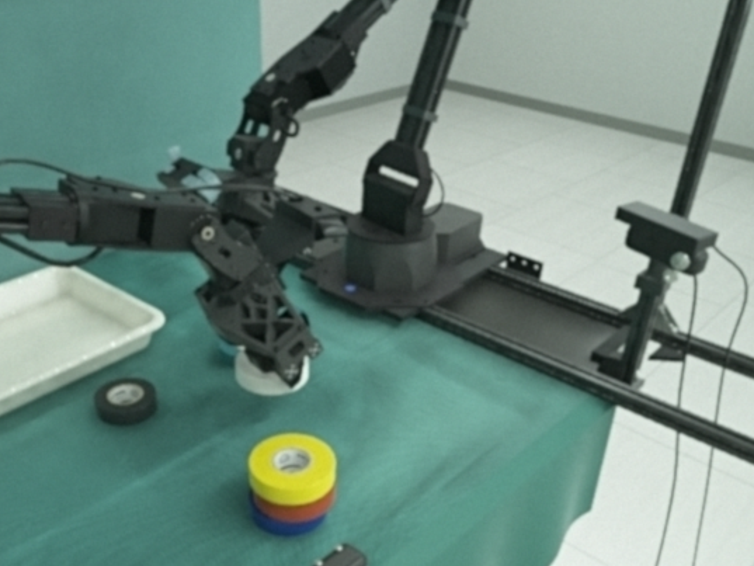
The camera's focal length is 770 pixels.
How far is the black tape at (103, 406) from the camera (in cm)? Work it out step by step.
Physical span ≈ 6.5 cm
Edge pixels: (94, 405), (157, 397)
Span in the image = sqrt((157 - 94)^2 + (405 - 397)^2) = 64 px
Distance from the camera = focal length * physical span / span in the image = 770 * 6.5 / 64 = 78.2 cm
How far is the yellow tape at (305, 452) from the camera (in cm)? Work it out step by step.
Physical span ≈ 7.4 cm
Edge pixels: (250, 469), (334, 469)
Span in the image = 334 - 250 = 84 px
Distance from the camera = focal length * physical span / span in the image = 770 * 7.4 / 84 = 67.8 cm
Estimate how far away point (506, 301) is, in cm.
109.4
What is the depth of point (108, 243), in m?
0.60
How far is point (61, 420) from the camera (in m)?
0.83
